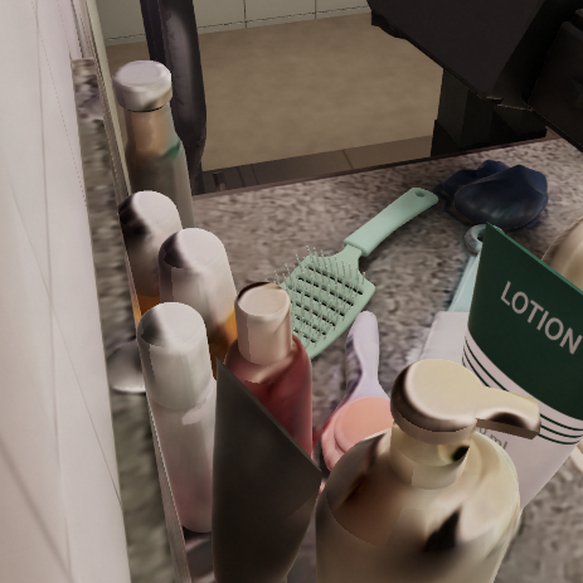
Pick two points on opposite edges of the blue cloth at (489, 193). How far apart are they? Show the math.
True size: about 9.3 cm
Edges: (443, 185), (547, 203)
Apparent size = sqrt((547 - 443)^2 + (203 - 185)^2) = 106 px
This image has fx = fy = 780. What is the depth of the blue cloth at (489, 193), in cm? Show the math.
Depth = focal length * true size / apparent size = 780 * 9.3 / 106 = 68.4 cm
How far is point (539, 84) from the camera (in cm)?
54.1
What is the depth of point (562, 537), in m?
0.471
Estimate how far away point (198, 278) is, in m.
0.427
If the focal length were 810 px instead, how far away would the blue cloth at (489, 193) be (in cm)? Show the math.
Depth = focal length * true size / apparent size = 810 * 9.3 / 106 = 71.1 cm
